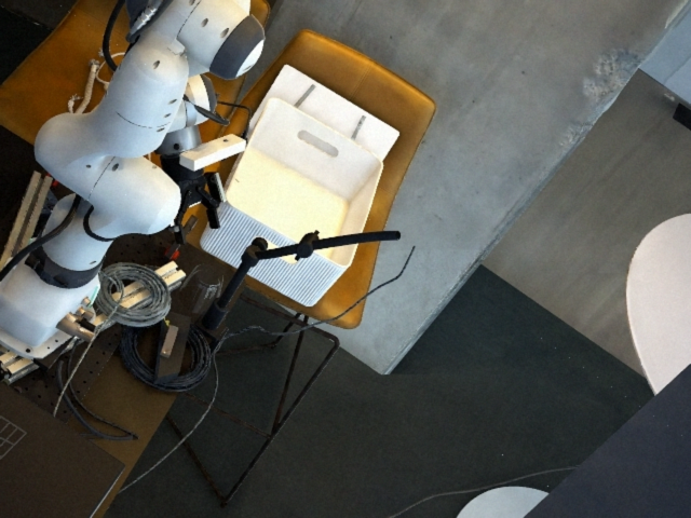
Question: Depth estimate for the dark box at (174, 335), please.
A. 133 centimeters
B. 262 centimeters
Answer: B

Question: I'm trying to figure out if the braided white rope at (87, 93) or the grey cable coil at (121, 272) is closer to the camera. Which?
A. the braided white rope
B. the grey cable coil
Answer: B

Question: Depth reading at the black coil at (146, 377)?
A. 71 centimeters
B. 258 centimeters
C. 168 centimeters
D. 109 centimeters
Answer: B

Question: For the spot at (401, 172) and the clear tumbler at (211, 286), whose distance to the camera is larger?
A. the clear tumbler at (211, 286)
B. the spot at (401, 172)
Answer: B

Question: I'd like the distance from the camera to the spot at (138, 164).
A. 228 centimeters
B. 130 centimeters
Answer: A

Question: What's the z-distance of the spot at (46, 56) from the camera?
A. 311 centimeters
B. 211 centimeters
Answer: A

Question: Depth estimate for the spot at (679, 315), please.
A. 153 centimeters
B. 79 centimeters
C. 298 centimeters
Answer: C

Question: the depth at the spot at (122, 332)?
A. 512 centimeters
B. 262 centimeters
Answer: B

